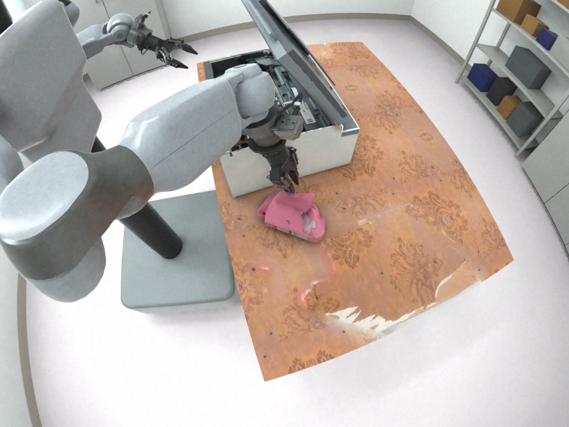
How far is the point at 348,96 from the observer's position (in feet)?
3.27

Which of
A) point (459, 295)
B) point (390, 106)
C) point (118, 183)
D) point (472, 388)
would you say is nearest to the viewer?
point (118, 183)

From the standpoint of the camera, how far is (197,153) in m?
0.30

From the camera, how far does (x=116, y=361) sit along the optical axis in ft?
3.92

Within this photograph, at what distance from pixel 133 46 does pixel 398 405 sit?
6.300 ft

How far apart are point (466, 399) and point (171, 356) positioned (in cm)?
165.1

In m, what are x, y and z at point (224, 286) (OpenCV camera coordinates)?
(-0.262, 0.317, 1.148)

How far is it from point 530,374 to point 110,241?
113.79 inches

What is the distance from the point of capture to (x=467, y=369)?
113.1 centimetres

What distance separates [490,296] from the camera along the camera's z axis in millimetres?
1314

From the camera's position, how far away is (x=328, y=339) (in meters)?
0.61

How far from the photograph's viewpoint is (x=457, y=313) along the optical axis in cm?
128.9

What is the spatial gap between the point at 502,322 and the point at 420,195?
4.116ft

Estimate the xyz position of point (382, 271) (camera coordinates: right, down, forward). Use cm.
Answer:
(26.0, 15.3, 68.5)

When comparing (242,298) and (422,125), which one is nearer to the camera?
(242,298)

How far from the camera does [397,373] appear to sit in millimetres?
1169

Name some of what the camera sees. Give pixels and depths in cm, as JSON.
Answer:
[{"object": "pink cloth", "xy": [300, 222], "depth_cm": 69.8}]

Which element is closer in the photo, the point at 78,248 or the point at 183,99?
the point at 78,248
